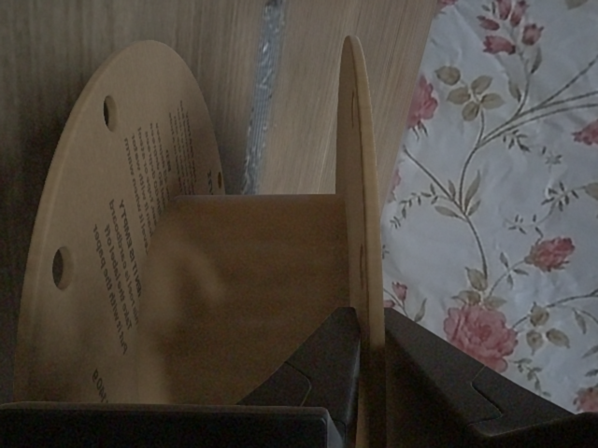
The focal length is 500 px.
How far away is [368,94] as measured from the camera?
108 mm

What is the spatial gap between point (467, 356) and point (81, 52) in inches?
7.22

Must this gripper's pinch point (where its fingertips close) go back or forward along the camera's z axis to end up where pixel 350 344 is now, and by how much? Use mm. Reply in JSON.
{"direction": "back", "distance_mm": 27}

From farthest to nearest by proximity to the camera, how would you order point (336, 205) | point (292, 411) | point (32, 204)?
point (32, 204) → point (336, 205) → point (292, 411)

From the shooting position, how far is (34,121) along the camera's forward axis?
18.8cm

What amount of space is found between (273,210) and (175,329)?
4.8 centimetres

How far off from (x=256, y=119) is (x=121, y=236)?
19.0 centimetres

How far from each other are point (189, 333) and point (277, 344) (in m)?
0.025

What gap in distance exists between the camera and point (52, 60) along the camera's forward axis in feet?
0.608

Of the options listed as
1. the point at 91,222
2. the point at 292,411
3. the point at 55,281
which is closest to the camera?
the point at 292,411

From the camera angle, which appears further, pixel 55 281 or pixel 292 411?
pixel 55 281

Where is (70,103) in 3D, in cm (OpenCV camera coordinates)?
(-9.1, -4.8, 19.7)

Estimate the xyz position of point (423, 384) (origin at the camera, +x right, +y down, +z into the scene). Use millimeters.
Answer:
(17, 22, 69)

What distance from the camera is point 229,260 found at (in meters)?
0.145

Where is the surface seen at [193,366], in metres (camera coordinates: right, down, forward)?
(-0.029, 0.040, 0.138)

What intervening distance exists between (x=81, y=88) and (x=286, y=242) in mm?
115

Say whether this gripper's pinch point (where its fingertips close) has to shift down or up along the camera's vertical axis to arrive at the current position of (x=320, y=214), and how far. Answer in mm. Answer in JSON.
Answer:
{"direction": "up", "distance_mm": 27}

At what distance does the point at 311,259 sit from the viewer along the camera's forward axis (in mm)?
144

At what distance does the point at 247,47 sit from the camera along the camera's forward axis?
0.899 ft

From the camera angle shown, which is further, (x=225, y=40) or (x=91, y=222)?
(x=225, y=40)

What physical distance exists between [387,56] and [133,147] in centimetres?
34.3

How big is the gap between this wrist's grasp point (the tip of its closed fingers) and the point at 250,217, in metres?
0.062

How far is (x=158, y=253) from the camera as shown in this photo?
0.148 meters

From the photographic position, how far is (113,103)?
0.126 metres

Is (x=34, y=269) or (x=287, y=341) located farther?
(x=287, y=341)

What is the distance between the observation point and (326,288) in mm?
140

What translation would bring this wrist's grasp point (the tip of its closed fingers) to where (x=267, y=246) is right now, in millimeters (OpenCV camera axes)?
(-22, -17, 39)
